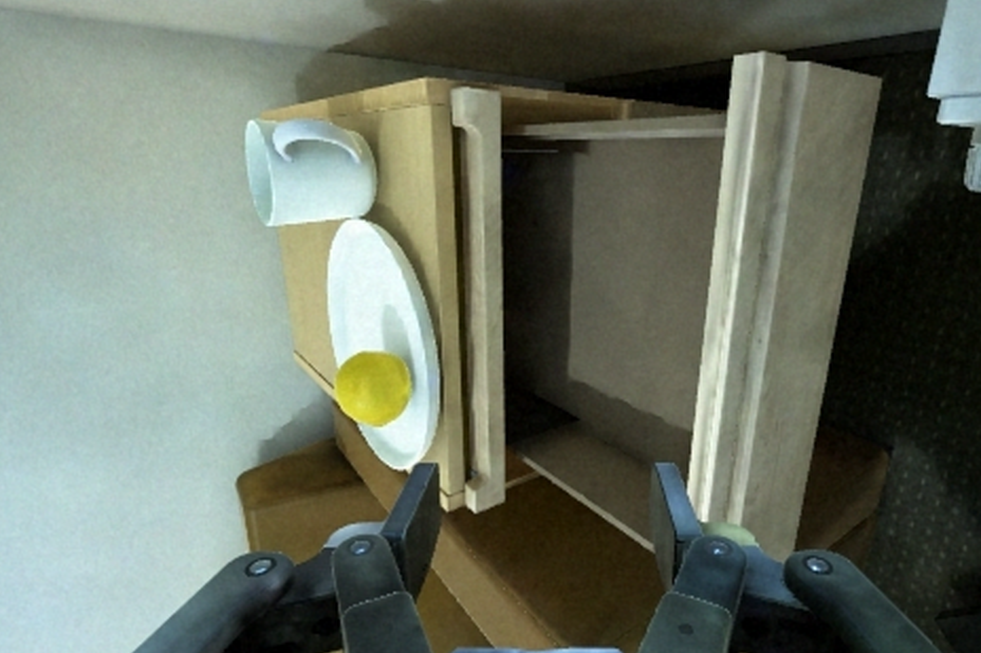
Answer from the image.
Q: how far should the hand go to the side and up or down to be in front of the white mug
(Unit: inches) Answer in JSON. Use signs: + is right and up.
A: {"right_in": -8.0, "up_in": 4.2}
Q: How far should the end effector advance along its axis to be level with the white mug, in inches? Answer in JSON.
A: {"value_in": 14.4}
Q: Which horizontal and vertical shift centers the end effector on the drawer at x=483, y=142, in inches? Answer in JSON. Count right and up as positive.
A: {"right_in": -2.1, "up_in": 4.7}
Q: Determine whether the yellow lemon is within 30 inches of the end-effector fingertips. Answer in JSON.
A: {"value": true}
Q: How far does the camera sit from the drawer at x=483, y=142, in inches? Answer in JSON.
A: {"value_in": 17.7}
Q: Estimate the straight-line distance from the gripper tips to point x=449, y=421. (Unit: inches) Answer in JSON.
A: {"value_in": 14.6}
